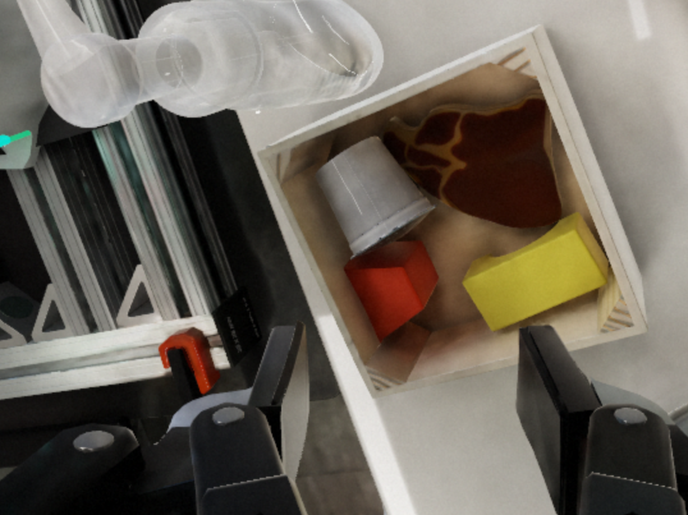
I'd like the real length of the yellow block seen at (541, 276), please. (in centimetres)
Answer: 6.5 cm.
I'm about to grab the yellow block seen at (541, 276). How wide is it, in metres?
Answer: 0.031 m.
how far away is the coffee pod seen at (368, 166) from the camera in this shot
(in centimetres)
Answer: 32.5 cm.
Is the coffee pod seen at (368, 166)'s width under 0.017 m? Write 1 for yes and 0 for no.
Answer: 0
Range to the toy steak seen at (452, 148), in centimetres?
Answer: 33.7 cm.
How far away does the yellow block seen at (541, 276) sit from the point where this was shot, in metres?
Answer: 0.321 m.
